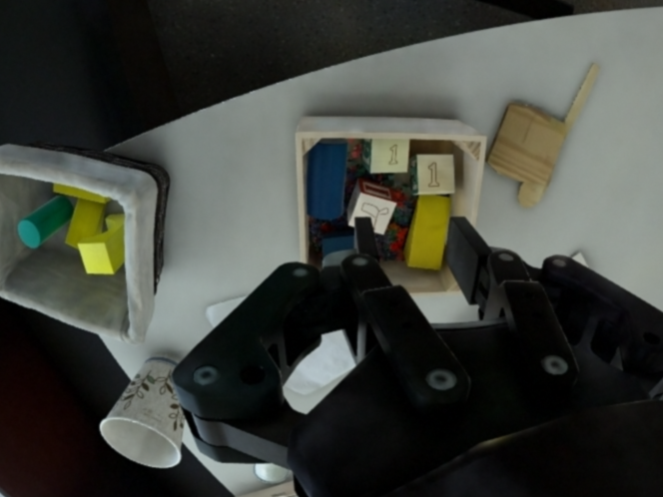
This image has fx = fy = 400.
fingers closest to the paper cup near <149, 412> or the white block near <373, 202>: white block
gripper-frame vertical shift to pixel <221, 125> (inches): up by 1.0
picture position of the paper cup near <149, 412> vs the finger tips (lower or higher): lower
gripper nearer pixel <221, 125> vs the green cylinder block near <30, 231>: pixel <221, 125>
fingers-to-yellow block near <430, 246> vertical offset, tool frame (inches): down by 2.9
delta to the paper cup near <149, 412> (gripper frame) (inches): left by 8.3; down by 8.8; forward by 3.0
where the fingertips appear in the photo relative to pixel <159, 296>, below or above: above
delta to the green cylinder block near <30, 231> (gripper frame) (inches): left by 11.7; down by 1.7; forward by 4.0
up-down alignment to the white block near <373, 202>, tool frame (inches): down by 1.2
